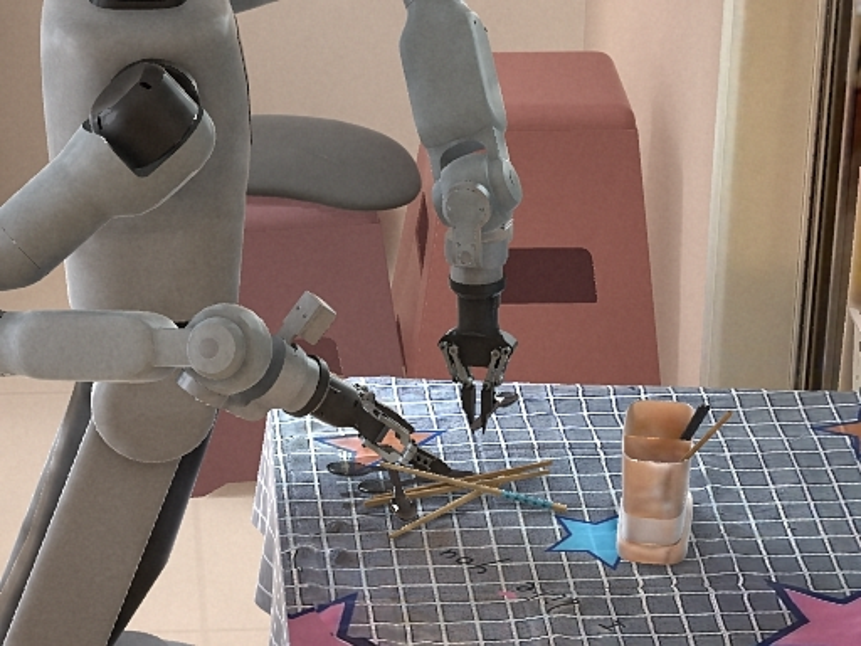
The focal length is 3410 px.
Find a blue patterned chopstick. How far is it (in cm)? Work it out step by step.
Location: (523, 498)
Edge pixels: (379, 462), (566, 509)
Apparent size = √((566 − 379)² + (509 − 462)²) = 193 px
Physical size ≈ 24.0 cm
Distance = focal length × physical size / apparent size = 3410 × 24.0 / 193 = 424.0 cm
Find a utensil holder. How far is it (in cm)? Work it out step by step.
Location: (663, 530)
Edge pixels: (622, 480), (689, 484)
Apparent size = √((689 − 622)² + (484 − 480)²) = 67 px
Physical size ≈ 7.9 cm
Distance = focal length × physical size / apparent size = 3410 × 7.9 / 67 = 402.1 cm
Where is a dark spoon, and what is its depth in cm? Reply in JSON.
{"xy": [401, 507], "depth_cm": 414.5}
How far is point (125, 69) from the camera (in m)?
3.701
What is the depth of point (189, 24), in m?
3.730
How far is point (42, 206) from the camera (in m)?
3.629
